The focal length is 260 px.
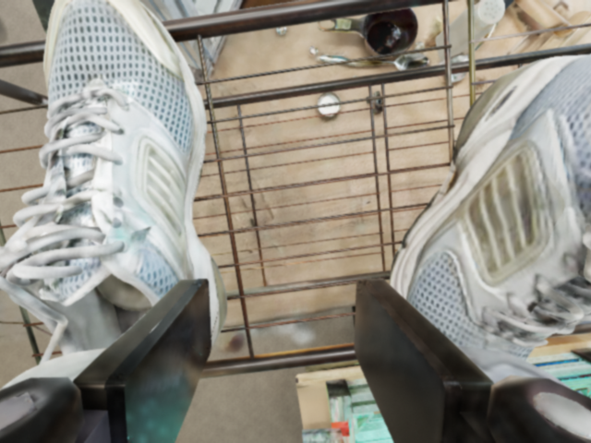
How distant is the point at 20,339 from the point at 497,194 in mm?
2033

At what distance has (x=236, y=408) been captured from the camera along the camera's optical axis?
4.728 feet

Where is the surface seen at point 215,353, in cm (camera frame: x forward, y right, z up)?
(138.6, -43.2, -70.9)

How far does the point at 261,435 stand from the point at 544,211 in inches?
71.76

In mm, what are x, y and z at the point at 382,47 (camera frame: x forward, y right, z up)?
(496, 158, 320)

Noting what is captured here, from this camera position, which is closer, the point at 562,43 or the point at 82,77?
the point at 82,77

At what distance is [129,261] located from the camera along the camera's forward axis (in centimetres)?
11.6

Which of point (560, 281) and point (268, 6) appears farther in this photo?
point (268, 6)

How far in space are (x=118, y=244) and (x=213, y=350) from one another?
148.6 cm

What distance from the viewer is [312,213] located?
53.9cm

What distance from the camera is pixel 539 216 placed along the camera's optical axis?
155mm

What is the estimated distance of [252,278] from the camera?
1.809 ft

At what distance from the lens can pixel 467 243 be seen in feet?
0.594

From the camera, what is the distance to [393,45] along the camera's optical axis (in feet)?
1.631

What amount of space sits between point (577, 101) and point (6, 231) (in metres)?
1.909

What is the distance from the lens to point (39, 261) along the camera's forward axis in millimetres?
93

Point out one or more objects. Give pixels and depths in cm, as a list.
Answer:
- dark wire rack (321, 13): 19.8 cm

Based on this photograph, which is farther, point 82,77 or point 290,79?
point 290,79
